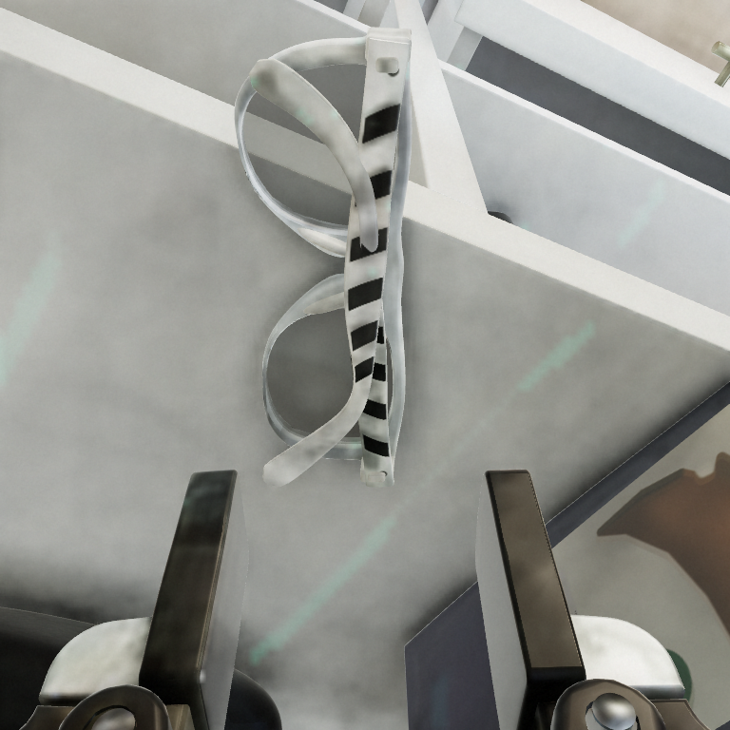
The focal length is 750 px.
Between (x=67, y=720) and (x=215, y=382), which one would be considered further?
(x=215, y=382)

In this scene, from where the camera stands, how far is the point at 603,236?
41.5 centimetres

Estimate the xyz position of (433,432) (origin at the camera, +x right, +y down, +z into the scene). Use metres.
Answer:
(0.021, 0.021, 0.234)

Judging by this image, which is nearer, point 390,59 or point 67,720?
point 67,720

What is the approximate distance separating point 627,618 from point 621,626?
0.120 meters

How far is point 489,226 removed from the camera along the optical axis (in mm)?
213

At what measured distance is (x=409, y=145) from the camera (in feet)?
0.563

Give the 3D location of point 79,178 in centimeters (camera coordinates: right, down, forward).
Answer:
(-7.0, -4.6, 18.6)

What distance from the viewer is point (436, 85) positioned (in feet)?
1.070

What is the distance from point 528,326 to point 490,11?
24.8cm

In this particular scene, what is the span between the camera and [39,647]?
0.242 meters

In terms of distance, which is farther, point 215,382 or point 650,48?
point 650,48

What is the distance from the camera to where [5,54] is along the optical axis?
6.66 inches

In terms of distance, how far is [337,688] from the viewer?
315 millimetres

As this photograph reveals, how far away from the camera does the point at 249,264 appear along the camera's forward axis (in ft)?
0.655

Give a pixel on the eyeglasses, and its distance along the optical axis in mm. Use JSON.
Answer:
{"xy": [348, 165], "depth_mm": 158}

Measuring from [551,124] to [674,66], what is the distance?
6.41 inches

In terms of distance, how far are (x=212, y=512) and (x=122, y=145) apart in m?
0.111
